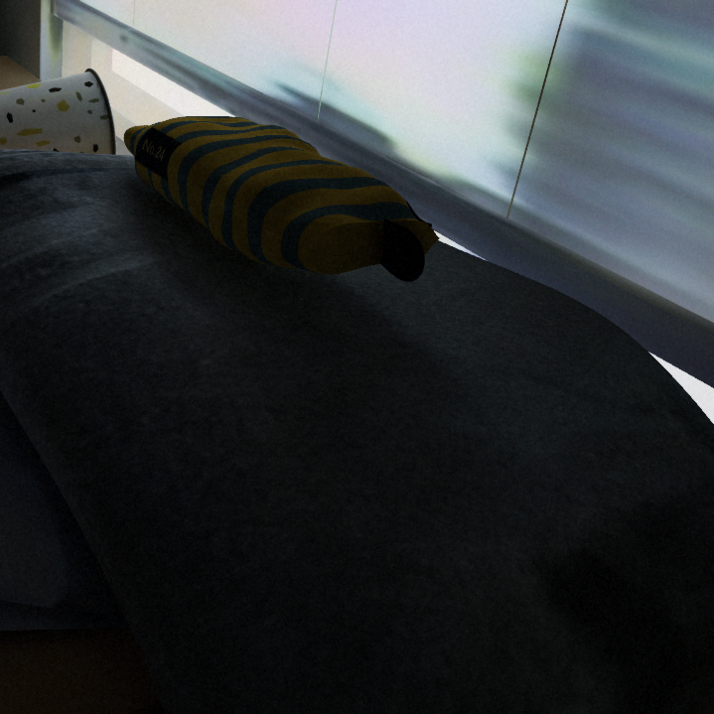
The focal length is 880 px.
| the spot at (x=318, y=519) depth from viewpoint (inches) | 11.0 |
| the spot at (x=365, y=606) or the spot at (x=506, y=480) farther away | spot at (x=506, y=480) |
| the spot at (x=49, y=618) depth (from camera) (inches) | 12.7 |
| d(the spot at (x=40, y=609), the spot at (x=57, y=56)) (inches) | 33.8 |
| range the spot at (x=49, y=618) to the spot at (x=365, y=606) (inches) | 5.2 |
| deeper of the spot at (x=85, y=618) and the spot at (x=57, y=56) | spot at (x=57, y=56) |
